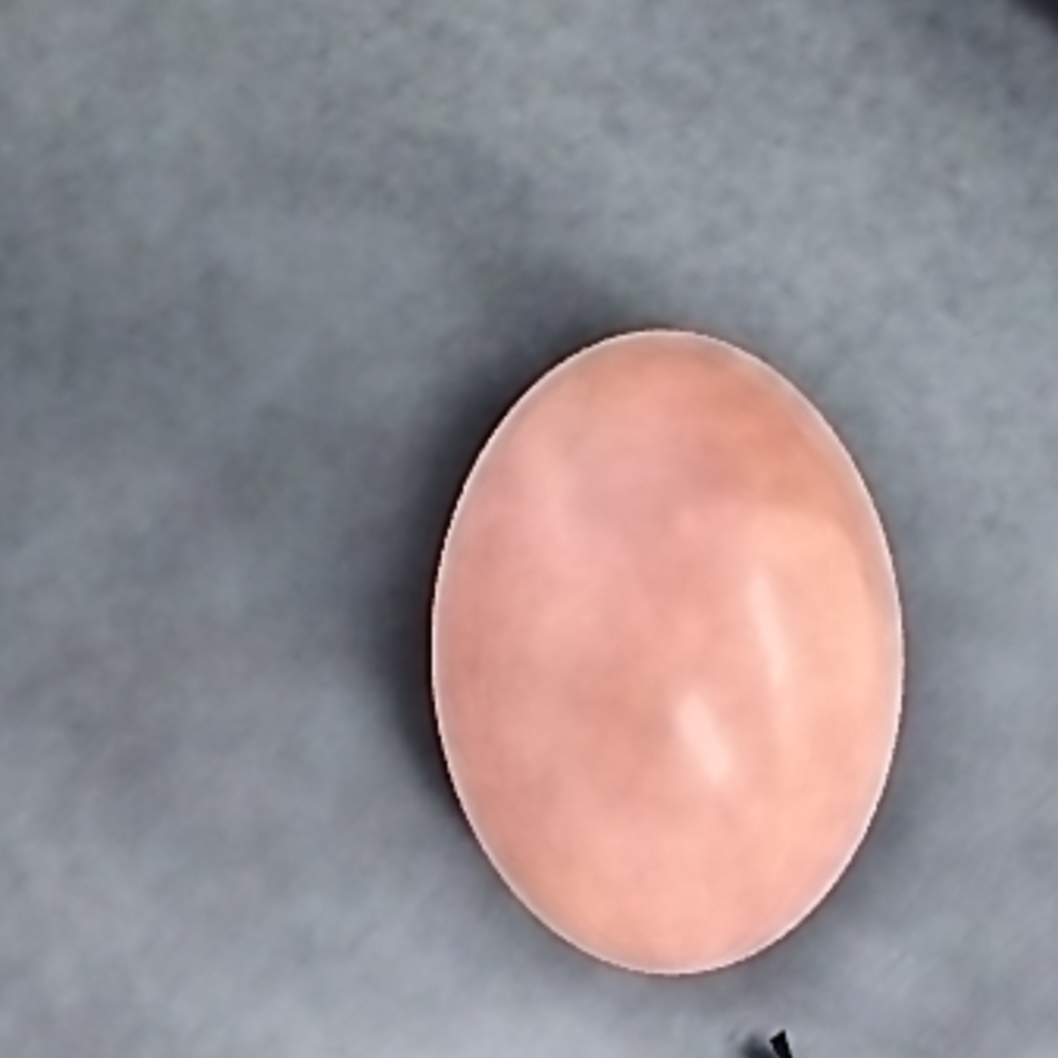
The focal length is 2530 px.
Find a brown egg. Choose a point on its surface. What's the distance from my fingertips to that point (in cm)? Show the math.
Where the fingertips would meet: pixel (501, 980), depth ≈ 13.0 cm
Brown egg: pixel (602, 674), depth ≈ 20.7 cm
Ahead = object depth - fingertip depth = 20.7 - 13.0 = 7.7 cm
Right of the fingertips ≈ 0.8 cm
Down from the fingertips ≈ -1.2 cm
Total distance = sqrt(ahead^2 + right^2 + down^2) = sqrt(7.7^2 + 0.8^2 + (-1.2)^2) = 7.8 cm
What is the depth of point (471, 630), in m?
0.22
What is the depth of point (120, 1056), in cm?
23.9
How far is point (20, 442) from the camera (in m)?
0.26
